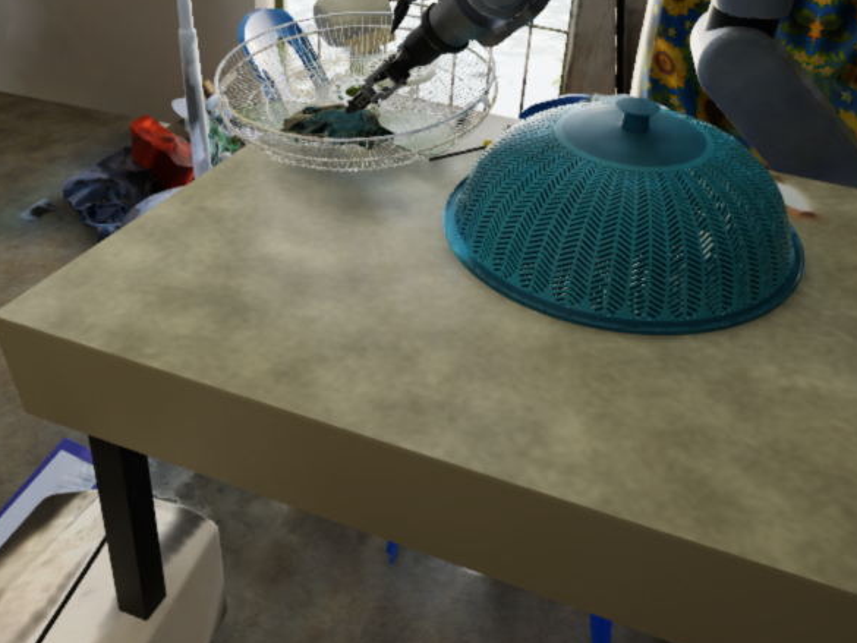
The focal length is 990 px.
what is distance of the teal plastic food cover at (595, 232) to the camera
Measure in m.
1.142m

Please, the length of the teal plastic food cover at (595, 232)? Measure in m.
0.433m

